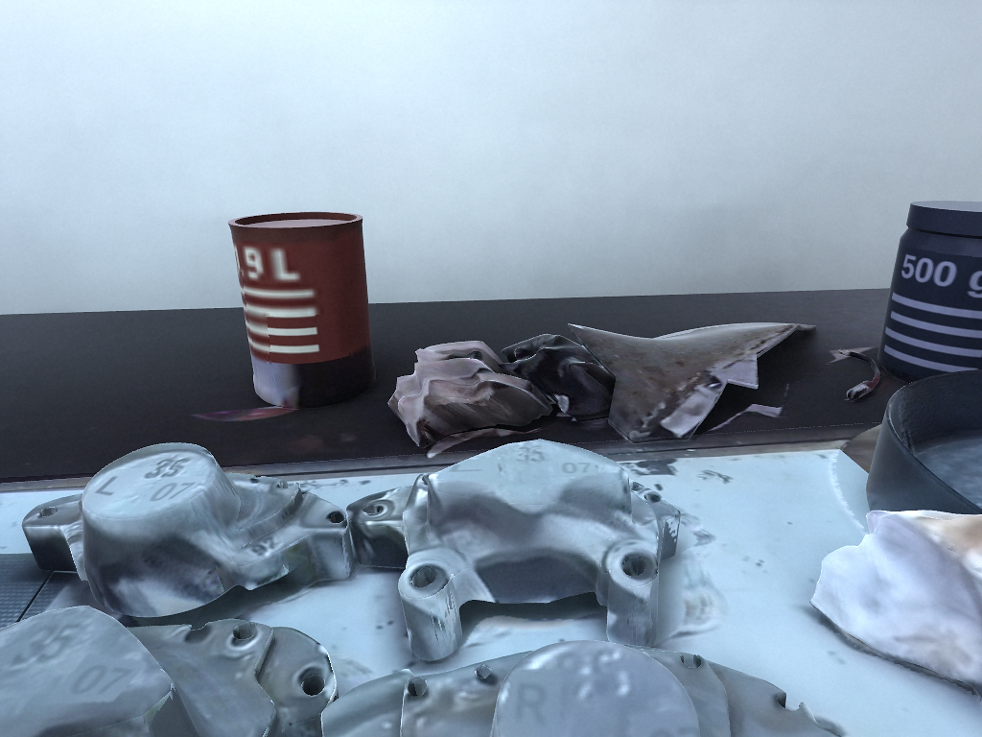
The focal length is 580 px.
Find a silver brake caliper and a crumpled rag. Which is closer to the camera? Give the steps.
Silver brake caliper: at (198, 527), depth ≈ 20.7 cm
Crumpled rag: at (465, 397), depth ≈ 33.4 cm
Depths: 20.7 < 33.4
Answer: silver brake caliper
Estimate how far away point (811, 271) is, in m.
0.719
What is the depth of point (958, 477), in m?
0.298
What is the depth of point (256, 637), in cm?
17.6
